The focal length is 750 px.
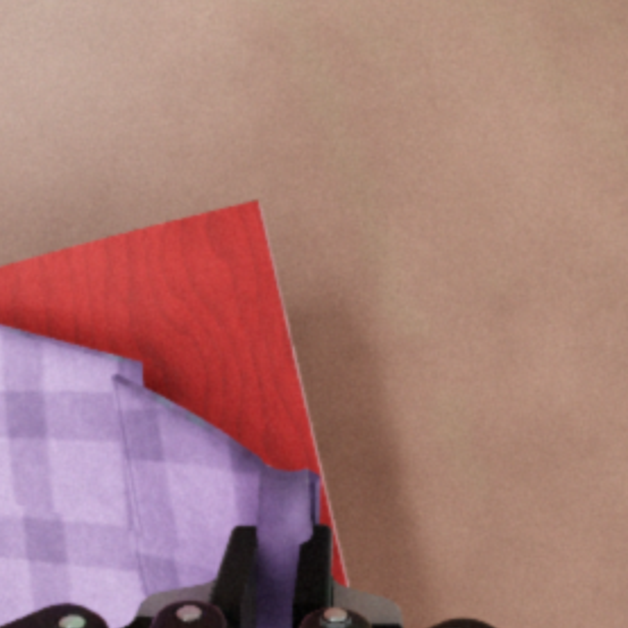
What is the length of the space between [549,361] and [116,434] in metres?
0.17

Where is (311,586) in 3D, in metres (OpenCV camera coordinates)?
(0.000, 0.048, 0.128)

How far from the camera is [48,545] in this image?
20.5 cm

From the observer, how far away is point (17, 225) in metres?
0.29

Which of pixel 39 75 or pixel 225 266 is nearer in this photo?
pixel 225 266

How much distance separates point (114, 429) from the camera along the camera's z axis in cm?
20.0

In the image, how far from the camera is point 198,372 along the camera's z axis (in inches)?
8.44

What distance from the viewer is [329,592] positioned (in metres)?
0.13

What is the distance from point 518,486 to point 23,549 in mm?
192

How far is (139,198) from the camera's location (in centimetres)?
28.7

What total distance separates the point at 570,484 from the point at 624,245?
101mm

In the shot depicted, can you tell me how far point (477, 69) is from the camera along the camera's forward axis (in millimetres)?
287

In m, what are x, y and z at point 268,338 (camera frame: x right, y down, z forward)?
(-0.013, 0.007, 0.214)

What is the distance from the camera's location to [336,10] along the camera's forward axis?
0.28m

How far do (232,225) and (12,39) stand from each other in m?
0.15

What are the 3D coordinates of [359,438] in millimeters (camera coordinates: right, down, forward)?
(18, 49, 292)

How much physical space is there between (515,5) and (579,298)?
124 mm

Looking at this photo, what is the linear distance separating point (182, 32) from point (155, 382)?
0.15m

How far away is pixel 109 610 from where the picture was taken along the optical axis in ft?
0.67
